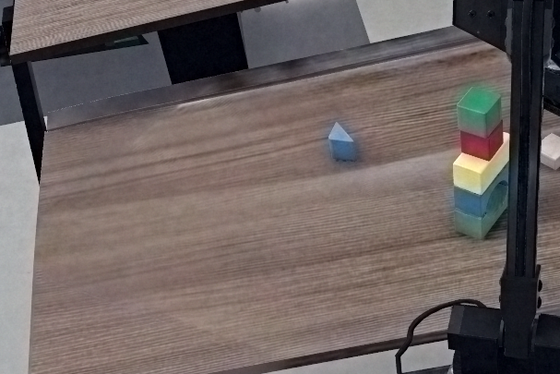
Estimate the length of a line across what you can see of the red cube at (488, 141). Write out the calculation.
Physical size ≈ 3.9 cm
Edges: (461, 149), (503, 138)
Size in the image = √((503 - 461)² + (149 - 138)²) = 43 px
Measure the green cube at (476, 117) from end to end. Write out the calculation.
Physical size ≈ 4.1 cm
Edges: (472, 133), (485, 90)
Size in the image = √((485 - 472)² + (133 - 90)²) = 45 px
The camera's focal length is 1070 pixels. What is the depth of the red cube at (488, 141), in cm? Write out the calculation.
Distance from the camera = focal length × physical size / size in the image = 1070 × 3.9 / 43 = 97.0 cm
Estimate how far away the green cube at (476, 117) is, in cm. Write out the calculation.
Distance from the camera = focal length × physical size / size in the image = 1070 × 4.1 / 45 = 97.5 cm
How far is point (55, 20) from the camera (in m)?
1.236
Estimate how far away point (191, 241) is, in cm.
112.1
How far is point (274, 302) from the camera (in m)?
1.038
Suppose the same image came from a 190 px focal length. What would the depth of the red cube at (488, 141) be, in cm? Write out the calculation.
Distance from the camera = focal length × physical size / size in the image = 190 × 3.9 / 43 = 17.2 cm
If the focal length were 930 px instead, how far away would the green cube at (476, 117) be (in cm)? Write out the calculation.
Distance from the camera = focal length × physical size / size in the image = 930 × 4.1 / 45 = 84.7 cm
